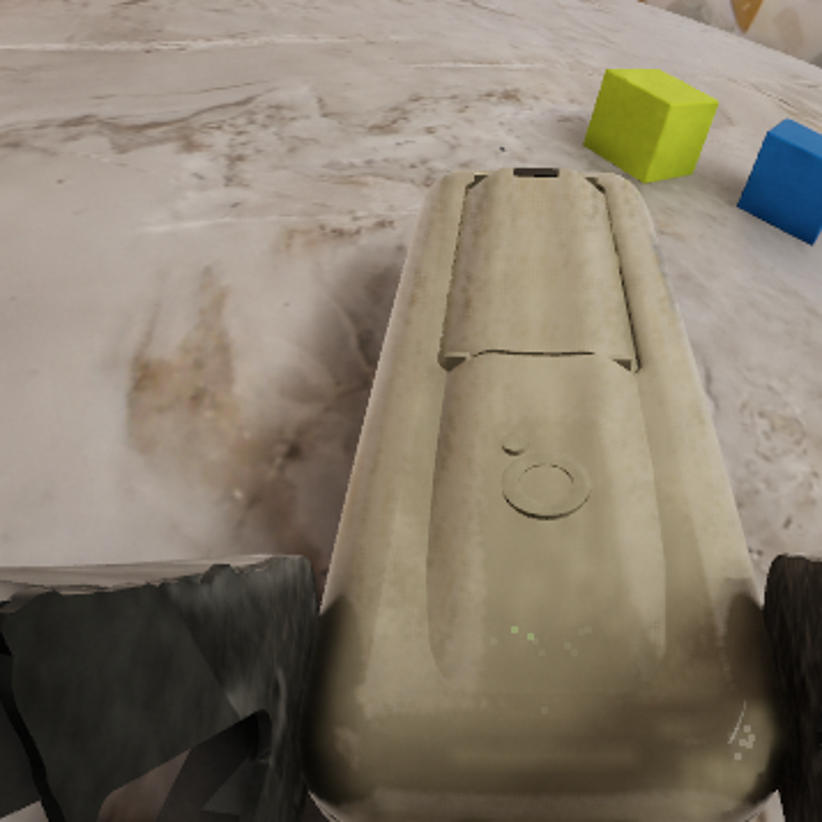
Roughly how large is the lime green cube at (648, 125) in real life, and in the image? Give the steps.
Physical size ≈ 4.0 cm
Endpoints: (594, 105), (702, 145)
Apparent size = √((702 - 594)² + (145 - 105)²) = 115 px
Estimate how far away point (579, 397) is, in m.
0.094
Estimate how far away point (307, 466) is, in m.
0.130
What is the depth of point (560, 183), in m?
0.146
